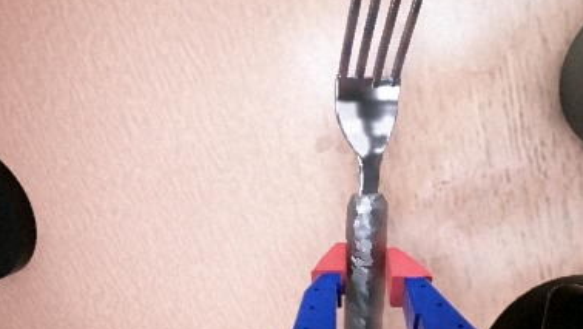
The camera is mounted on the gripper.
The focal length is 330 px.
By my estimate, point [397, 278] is 11.0cm from the camera.
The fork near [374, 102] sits 12.9cm from the camera.
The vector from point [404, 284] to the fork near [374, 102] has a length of 7.0cm.
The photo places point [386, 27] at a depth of 11.5cm.
